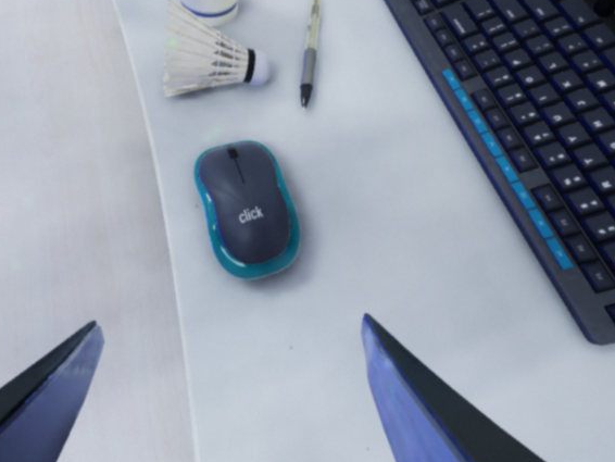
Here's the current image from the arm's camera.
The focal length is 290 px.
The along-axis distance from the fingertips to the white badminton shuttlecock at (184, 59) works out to 144 millimeters.
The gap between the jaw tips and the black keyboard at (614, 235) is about 263 millimeters.
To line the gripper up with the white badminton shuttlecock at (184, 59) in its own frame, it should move 39 millimeters to the left and 88 millimeters up.
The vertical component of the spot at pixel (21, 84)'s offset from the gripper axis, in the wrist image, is 69 millimeters up.
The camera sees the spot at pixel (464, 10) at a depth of 262 millimeters.
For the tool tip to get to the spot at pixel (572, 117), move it 247 millimeters to the right, 48 millimeters up and 141 millimeters forward.
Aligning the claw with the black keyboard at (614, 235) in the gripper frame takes 248 millimeters to the right and 21 millimeters down.
